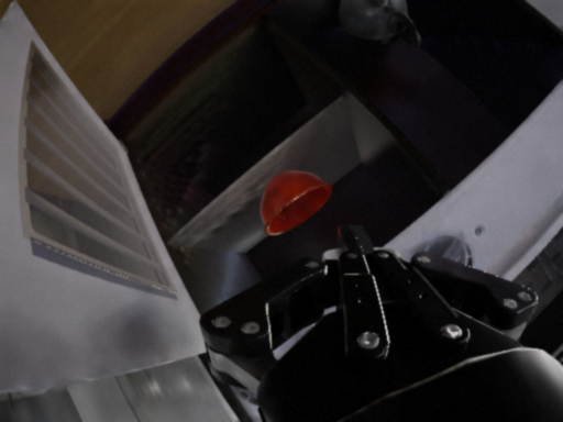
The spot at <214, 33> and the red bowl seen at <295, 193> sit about 0.28 m from each other.
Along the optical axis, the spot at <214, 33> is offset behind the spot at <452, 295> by 0.27 m.
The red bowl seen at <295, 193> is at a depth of 0.35 m.
